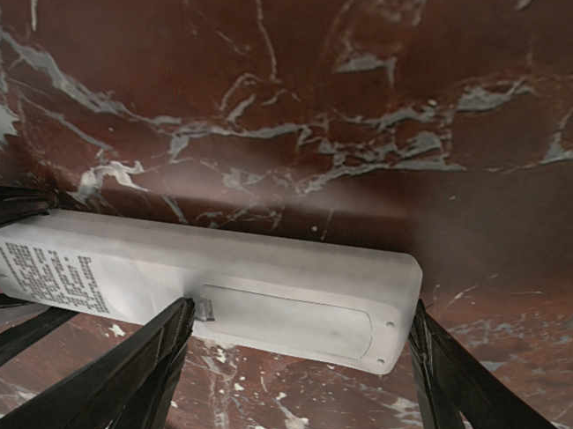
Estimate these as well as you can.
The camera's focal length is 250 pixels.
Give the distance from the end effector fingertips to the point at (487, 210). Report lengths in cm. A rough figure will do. 8
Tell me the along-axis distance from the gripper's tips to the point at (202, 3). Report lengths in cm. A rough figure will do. 2
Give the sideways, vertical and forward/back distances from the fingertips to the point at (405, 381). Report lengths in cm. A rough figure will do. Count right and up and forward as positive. [5, -7, 1]
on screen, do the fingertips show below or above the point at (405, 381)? above
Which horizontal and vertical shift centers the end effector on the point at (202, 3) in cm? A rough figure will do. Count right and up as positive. [-3, 10]
